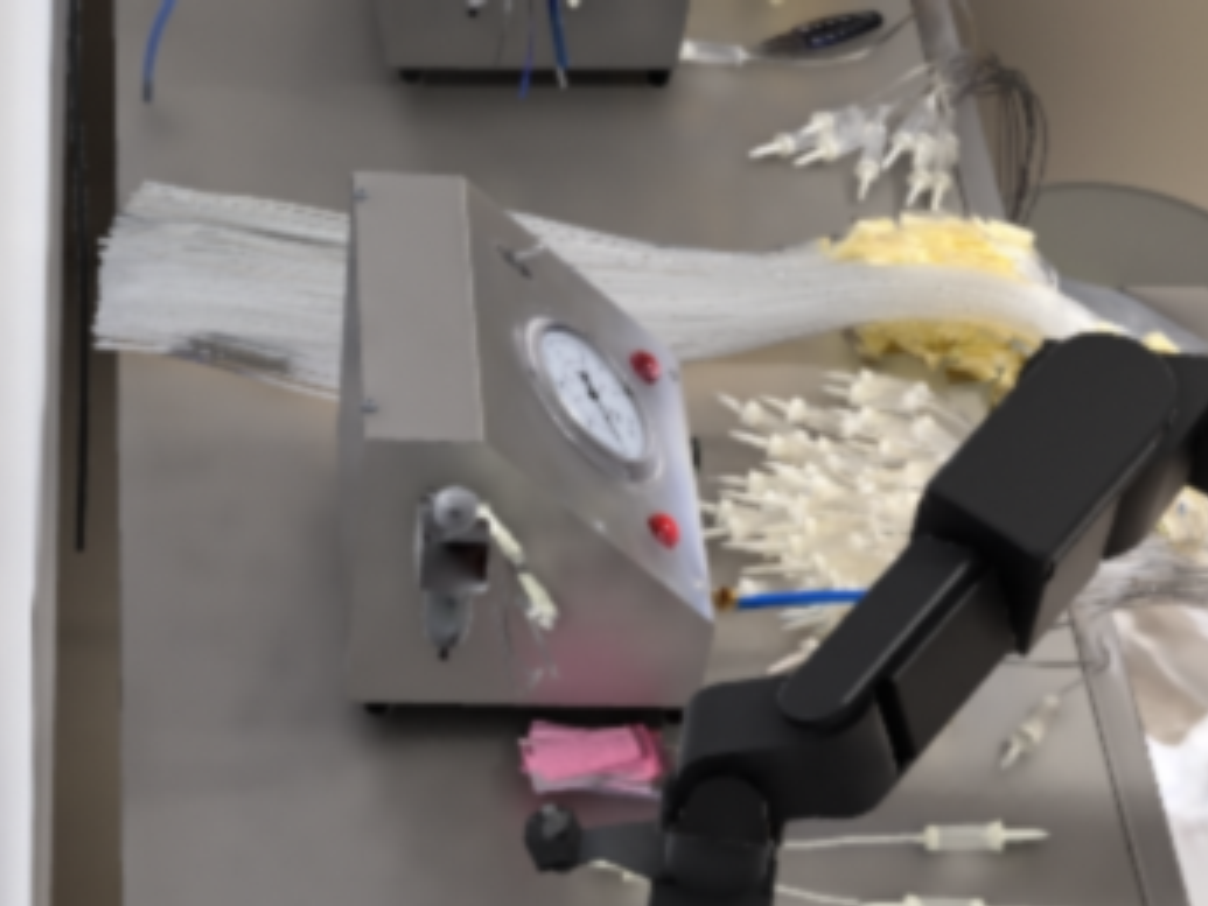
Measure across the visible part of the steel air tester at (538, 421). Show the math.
Physical size ≈ 29.8 cm
Opposite edges: (532, 705), (543, 245)
Size in the image = √((543 − 532)² + (705 − 245)²) = 460 px
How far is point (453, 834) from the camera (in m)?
2.414
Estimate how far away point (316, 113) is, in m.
2.925
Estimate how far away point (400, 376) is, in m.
2.363
